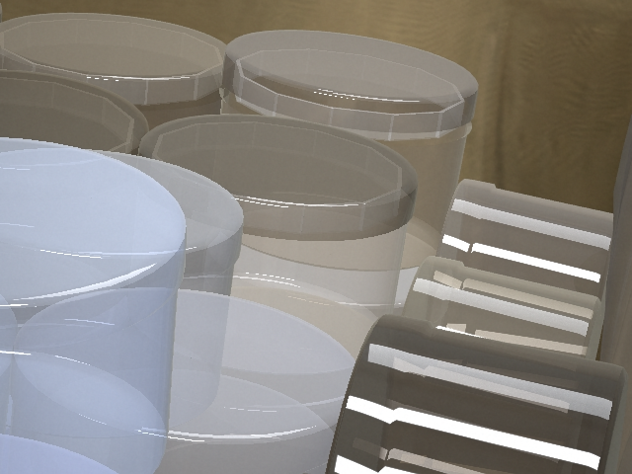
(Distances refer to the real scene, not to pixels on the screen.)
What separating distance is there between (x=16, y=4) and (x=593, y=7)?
0.234 m

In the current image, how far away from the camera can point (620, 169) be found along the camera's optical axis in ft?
2.955

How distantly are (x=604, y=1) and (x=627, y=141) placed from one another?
0.067 metres

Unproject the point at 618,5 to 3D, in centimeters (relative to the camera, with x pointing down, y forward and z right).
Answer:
(-8.6, 93.0, 11.3)

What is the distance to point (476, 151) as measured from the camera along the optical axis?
0.962 m

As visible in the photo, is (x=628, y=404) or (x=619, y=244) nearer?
(x=628, y=404)

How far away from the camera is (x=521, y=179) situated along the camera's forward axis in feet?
3.146

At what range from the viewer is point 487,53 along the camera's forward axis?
95.0 cm

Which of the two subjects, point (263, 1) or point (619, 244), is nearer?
point (619, 244)

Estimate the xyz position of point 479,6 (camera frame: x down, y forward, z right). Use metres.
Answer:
(-0.088, 0.948, 0.062)

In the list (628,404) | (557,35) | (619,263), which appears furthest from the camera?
(557,35)

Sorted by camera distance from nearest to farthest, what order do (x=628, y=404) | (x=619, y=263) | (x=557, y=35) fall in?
(x=628, y=404), (x=619, y=263), (x=557, y=35)

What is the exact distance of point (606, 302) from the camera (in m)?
0.873

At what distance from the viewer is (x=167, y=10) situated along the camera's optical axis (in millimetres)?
986

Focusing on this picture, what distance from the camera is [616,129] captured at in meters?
0.935

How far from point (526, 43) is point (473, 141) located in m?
0.045

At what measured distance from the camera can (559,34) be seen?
3.077 feet

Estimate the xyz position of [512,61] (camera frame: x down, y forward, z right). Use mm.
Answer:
(-67, 947, 75)

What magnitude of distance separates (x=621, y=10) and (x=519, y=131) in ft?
0.202

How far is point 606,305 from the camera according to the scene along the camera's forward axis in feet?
2.857

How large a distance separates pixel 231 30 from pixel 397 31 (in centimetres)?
6.7

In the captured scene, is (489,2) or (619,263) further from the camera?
(489,2)

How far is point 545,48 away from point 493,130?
1.53 inches
